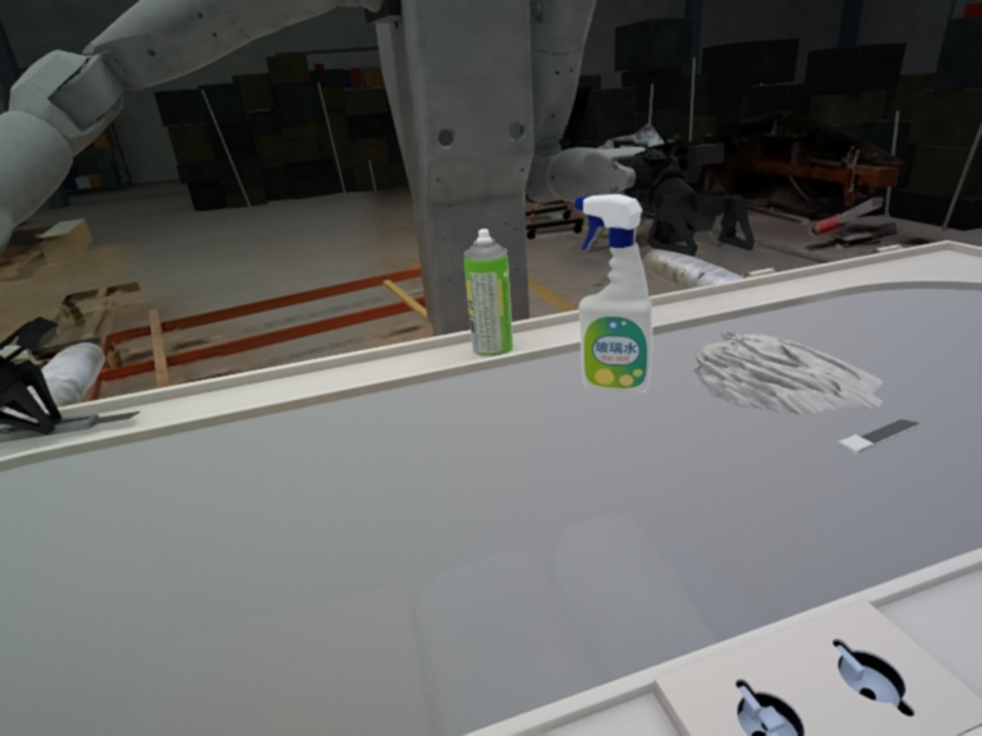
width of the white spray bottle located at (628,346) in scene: 9 cm
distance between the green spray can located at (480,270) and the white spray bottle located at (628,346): 24 cm
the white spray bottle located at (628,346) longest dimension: 19 cm
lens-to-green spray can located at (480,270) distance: 84 cm
